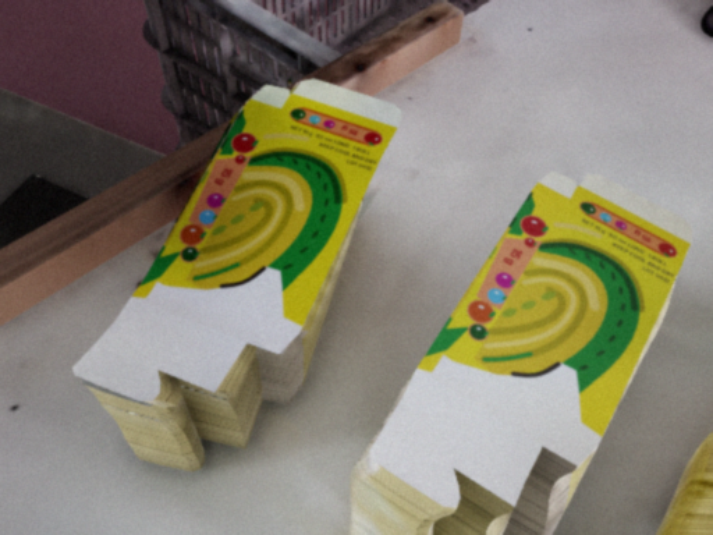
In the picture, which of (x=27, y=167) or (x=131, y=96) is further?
(x=131, y=96)

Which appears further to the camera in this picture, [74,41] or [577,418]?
[74,41]

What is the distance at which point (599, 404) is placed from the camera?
300 millimetres

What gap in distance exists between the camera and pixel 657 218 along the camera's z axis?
1.170 feet

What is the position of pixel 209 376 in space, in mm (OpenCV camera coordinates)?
(-57, 42, 303)

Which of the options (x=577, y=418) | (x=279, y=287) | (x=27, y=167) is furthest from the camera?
(x=27, y=167)

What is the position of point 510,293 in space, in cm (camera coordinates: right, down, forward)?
(6.3, 1.1, 32.2)

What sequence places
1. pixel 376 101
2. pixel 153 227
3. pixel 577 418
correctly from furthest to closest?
pixel 153 227, pixel 376 101, pixel 577 418

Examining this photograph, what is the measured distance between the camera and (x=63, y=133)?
44.77 inches

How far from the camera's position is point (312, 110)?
0.374m

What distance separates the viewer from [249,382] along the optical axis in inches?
13.91

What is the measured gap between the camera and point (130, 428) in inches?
13.41

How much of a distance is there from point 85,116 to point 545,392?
4.347 feet

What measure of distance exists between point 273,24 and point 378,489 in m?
0.452

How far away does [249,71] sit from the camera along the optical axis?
70.6 cm

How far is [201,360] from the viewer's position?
1.012 feet

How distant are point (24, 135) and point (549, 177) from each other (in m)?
0.972

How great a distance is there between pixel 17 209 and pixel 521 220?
0.875 m

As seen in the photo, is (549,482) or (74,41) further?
(74,41)

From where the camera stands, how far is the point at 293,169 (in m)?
0.356

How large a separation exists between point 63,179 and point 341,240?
0.852 metres

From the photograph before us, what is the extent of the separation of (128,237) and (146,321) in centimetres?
14.7

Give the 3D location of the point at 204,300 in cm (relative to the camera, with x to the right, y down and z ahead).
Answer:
(-6.4, 1.4, 32.8)
